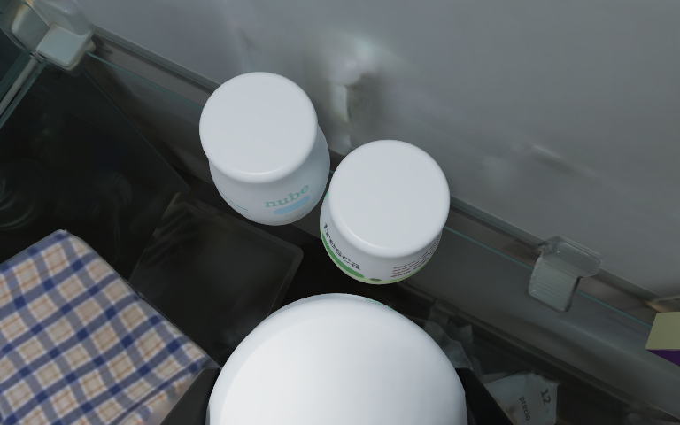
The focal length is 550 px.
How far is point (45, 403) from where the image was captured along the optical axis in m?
0.26

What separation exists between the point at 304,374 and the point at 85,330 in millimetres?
209

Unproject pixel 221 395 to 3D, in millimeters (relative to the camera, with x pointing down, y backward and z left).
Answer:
(31, -92, 20)

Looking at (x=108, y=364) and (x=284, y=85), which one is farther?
(x=108, y=364)

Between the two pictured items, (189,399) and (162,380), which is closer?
(189,399)

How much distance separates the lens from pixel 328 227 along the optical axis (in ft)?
0.73

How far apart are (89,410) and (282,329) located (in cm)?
20.7

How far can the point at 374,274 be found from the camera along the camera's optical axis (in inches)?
8.95

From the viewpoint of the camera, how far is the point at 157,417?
0.839 ft

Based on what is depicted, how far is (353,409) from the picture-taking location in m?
0.09

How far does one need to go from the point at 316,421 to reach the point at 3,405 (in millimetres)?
231

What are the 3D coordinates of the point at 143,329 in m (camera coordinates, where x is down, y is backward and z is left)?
(0.056, -0.263, 0.094)

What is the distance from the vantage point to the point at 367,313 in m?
0.10

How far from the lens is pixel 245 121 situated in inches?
8.29

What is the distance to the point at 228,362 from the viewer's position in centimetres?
9.4

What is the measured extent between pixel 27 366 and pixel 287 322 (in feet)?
0.73

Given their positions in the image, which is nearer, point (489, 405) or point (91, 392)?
point (489, 405)
